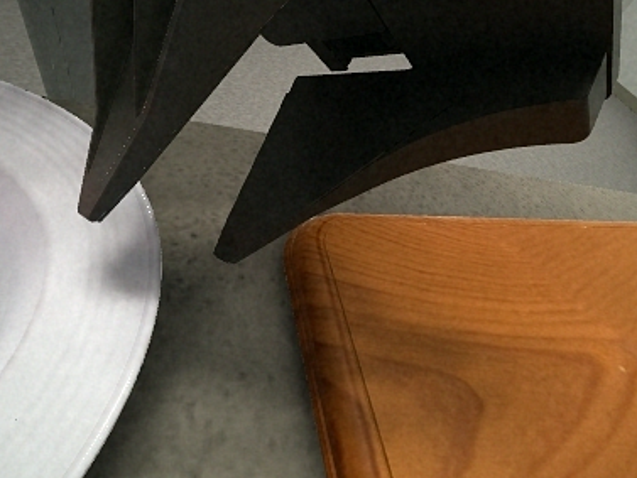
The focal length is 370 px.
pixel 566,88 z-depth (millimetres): 85
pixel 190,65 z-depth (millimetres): 72
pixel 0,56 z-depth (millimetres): 1487
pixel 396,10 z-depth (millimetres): 96
